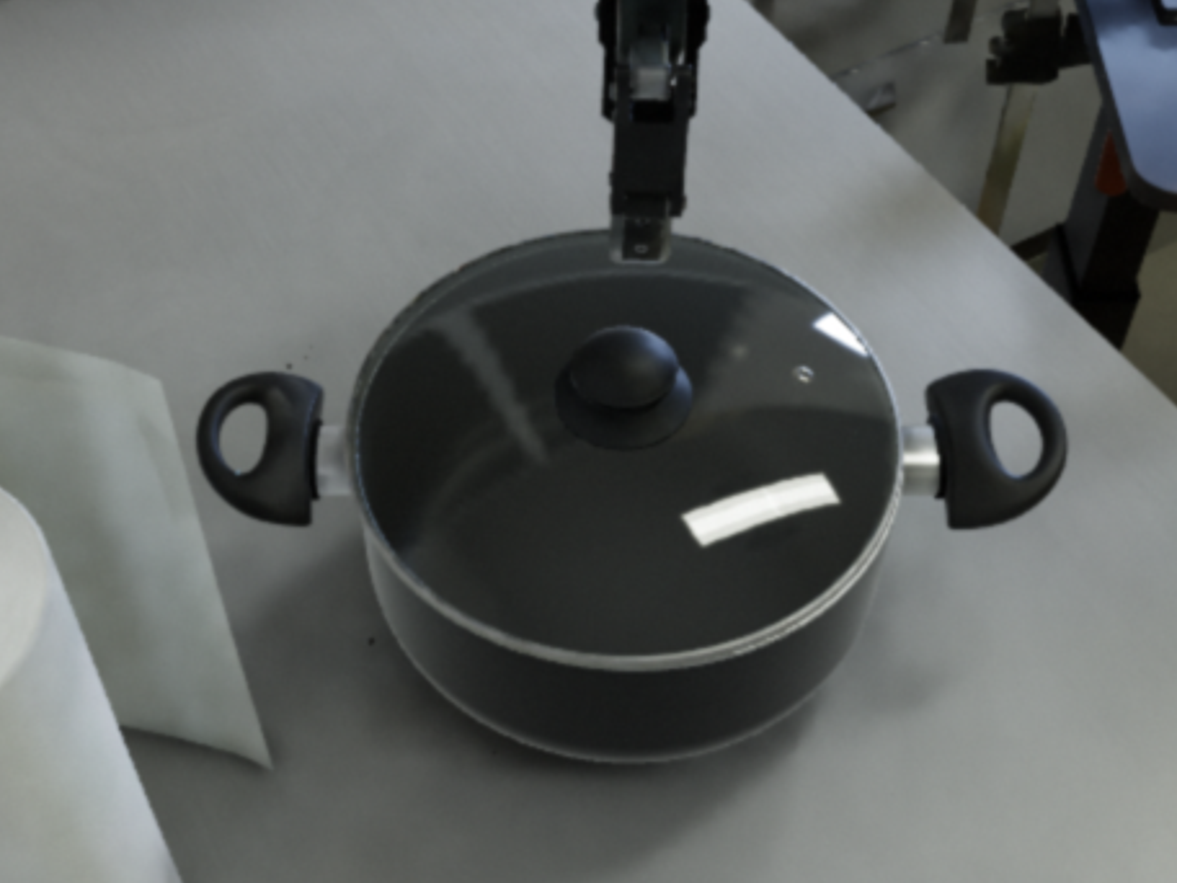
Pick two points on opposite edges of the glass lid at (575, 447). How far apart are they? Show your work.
Physical size ~ 24.6 cm
Edge pixels: (343, 447), (903, 447)
Size in pixels = 903 - 343 = 560 px
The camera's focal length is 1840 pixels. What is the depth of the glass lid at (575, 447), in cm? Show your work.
Distance from the camera = focal length * physical size / size in pixels = 1840 * 24.6 / 560 = 80.8 cm
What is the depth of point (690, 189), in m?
1.080
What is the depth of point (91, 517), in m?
0.719
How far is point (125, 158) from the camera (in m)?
1.118
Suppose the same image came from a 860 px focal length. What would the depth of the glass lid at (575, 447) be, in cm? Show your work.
Distance from the camera = focal length * physical size / size in pixels = 860 * 24.6 / 560 = 37.8 cm
